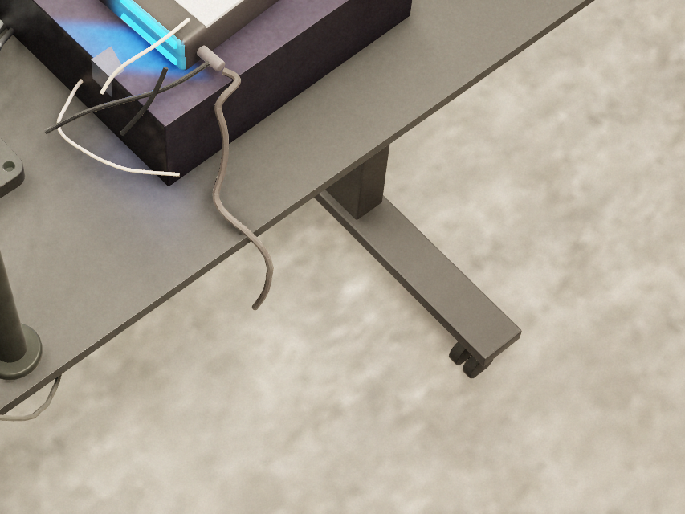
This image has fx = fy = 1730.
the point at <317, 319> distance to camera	8 feet
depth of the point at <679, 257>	8 feet
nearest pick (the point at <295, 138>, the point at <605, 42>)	the point at <295, 138>
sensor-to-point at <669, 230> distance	8 feet
